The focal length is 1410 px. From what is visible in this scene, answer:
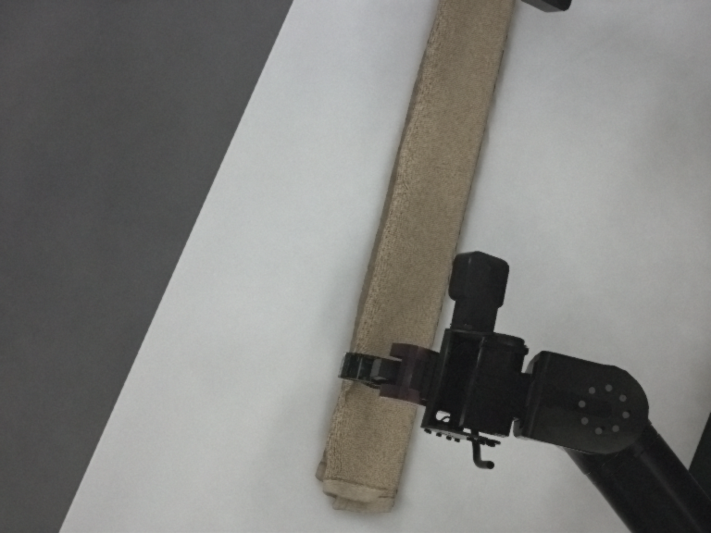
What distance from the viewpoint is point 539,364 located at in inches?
47.78

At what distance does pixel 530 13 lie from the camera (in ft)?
5.24

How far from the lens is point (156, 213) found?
239.9 cm

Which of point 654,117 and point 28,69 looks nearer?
point 654,117

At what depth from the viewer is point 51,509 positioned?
2328 mm

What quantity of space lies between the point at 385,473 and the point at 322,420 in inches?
3.59

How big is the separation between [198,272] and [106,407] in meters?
0.85

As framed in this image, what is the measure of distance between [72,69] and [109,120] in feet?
0.38

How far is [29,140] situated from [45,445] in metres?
0.53

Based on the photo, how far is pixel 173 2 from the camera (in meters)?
2.46

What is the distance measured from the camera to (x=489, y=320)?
1331mm

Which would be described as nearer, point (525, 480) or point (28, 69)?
point (525, 480)

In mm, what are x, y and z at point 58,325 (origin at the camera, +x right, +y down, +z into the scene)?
(-502, 99, 2378)

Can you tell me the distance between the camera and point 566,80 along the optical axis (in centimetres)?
158.1

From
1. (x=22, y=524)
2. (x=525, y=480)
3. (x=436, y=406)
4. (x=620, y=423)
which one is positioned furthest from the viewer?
(x=22, y=524)

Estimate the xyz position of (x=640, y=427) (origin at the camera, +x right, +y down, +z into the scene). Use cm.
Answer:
(24.2, 13.7, 119.7)

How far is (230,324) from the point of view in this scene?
1.56m
